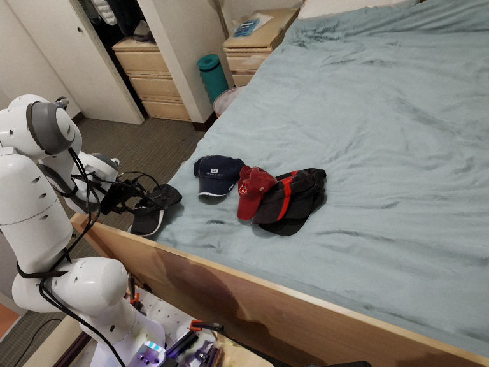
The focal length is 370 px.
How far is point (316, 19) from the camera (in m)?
2.070
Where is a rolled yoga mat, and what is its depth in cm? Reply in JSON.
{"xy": [214, 67], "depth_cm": 277.0}
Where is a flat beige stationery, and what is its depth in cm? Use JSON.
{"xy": [262, 18], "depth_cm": 271.3}
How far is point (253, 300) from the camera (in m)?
1.042
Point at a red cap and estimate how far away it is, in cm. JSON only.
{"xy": [248, 181], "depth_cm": 125.3}
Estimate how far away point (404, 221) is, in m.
1.128
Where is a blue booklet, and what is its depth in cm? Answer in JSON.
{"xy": [241, 28], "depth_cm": 267.6}
